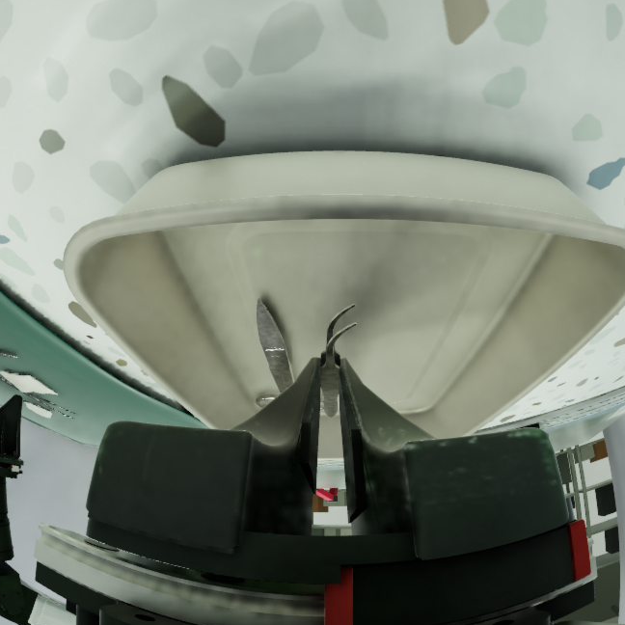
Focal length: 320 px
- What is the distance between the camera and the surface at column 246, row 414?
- about 224 mm
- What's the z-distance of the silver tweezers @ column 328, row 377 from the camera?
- about 128 mm
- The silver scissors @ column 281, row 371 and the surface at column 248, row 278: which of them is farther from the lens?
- the silver scissors @ column 281, row 371
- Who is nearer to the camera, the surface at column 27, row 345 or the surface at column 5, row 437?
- the surface at column 27, row 345
